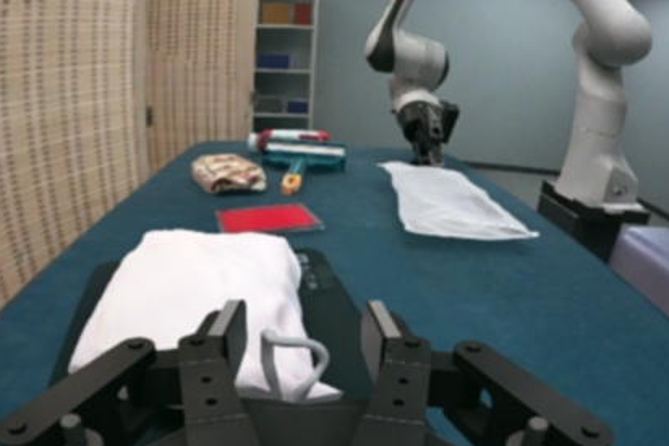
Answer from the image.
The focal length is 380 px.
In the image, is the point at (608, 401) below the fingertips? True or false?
True.

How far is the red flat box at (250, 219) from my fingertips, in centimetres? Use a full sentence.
The straight-line distance between the gripper tips and the red flat box at (250, 219) is 34.2 centimetres.

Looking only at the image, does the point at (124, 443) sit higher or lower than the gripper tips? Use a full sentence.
The point at (124, 443) is lower in the image.

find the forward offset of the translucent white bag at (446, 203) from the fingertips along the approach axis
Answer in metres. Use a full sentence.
The forward distance from the fingertips along the approach axis to the translucent white bag at (446, 203) is 0.326 metres.

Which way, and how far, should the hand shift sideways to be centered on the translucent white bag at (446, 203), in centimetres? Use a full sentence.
Compared with the fingertips, the translucent white bag at (446, 203) sits off to the side by 18.4 centimetres to the right.

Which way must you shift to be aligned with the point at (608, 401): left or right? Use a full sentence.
Horizontally, the point at (608, 401) is offset from the gripper to the right.

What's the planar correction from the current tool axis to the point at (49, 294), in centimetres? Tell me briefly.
Move 24.9 centimetres to the left and 5.1 centimetres down.

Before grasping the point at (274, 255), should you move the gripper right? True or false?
false

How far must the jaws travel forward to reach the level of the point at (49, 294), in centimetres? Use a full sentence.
The approach depth from the fingertips to the point at (49, 294) is about 15.2 centimetres.

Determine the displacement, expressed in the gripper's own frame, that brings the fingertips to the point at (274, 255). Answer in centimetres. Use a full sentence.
The gripper should go 2.7 centimetres to the left, 1.5 centimetres down and 18.4 centimetres forward.

